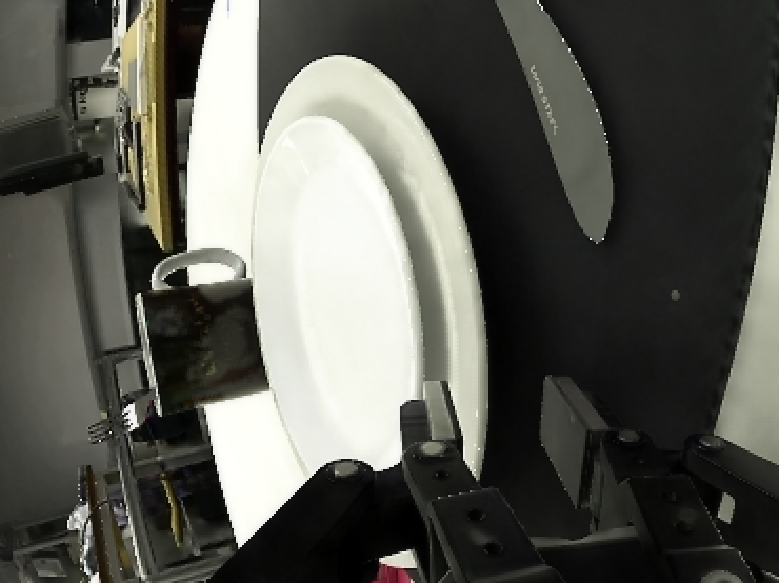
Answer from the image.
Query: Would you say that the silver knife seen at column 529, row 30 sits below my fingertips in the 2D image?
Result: No.
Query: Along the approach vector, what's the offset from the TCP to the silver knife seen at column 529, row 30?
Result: The silver knife seen at column 529, row 30: 2.4 cm.
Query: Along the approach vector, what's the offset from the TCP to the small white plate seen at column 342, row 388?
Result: The small white plate seen at column 342, row 388: 12.5 cm.
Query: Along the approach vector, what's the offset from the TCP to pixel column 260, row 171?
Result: Pixel column 260, row 171: 19.4 cm.
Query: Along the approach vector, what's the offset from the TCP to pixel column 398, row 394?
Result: Pixel column 398, row 394: 7.2 cm.
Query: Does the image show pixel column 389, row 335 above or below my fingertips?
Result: Pixel column 389, row 335 appears above the fingertips in the image.
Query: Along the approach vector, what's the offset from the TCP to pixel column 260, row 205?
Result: Pixel column 260, row 205: 18.0 cm.
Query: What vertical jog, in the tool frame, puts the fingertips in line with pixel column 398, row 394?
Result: Move 2.7 cm down.
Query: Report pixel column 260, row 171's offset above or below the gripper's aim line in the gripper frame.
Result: You'd move 6.3 cm up.
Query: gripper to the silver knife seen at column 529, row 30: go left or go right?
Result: Confirmed: right.
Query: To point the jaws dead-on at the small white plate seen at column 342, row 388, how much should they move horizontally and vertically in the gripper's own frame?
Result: Move 5.4 cm left and 4.6 cm down.
